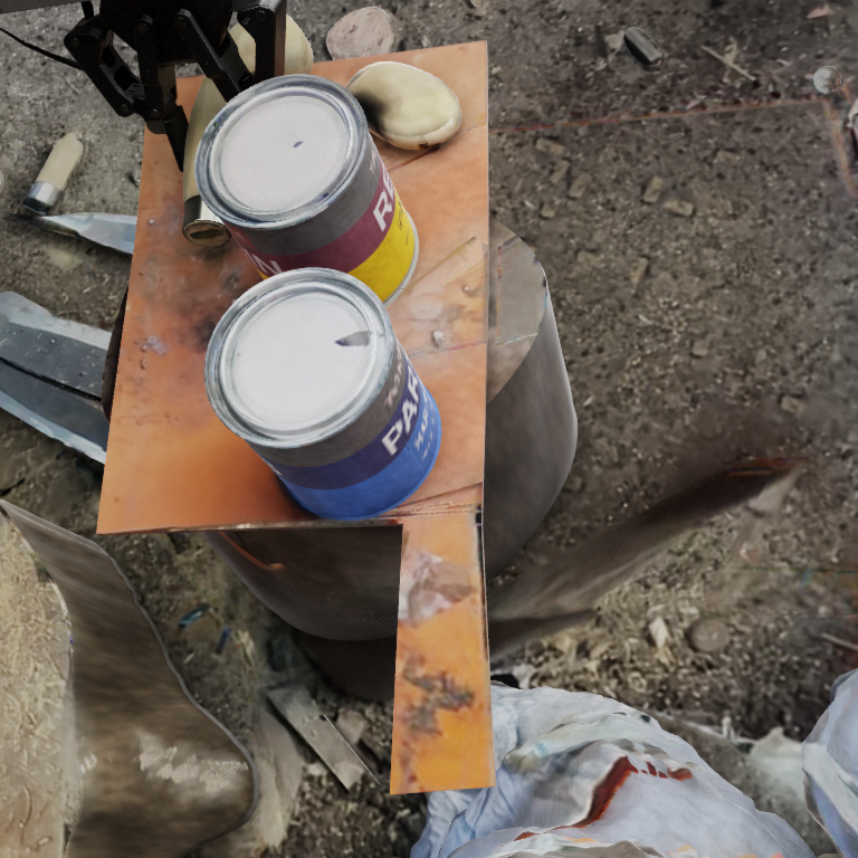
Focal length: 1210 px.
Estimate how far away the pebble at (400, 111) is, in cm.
78.7
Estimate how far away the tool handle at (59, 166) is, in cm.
119.7
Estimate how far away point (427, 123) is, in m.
0.758
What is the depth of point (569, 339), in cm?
102.3
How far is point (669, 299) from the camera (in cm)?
101.7
